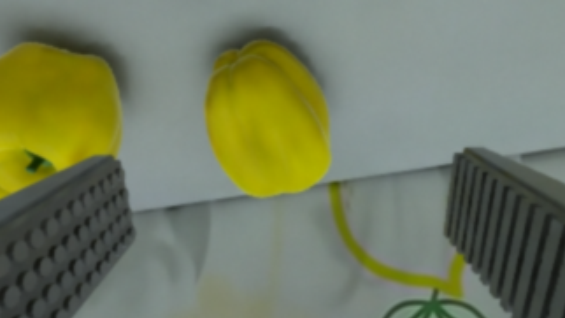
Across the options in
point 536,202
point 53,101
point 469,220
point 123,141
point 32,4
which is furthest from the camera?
point 123,141

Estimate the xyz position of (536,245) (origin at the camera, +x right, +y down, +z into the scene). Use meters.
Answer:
(0.040, 0.014, 0.058)

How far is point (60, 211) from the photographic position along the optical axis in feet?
0.222

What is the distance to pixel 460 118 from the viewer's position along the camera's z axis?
0.290m

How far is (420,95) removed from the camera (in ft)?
0.891

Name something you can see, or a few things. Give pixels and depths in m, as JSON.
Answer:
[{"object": "yellow pepper", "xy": [276, 150], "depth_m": 0.215}]

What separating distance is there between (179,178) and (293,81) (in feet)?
0.624

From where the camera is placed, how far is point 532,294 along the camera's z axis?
6.0 cm

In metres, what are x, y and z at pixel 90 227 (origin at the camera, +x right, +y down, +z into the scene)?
(-0.038, 0.014, 0.077)

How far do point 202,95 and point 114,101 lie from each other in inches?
2.53

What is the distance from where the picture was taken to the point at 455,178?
90 mm

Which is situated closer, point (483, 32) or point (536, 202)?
point (536, 202)

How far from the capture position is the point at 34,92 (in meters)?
0.198

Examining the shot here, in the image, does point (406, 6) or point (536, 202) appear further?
point (406, 6)

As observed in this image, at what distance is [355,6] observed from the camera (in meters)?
0.218

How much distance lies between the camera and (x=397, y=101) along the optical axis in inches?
10.89

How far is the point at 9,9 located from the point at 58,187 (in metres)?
0.207

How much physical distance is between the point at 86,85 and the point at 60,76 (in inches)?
0.50
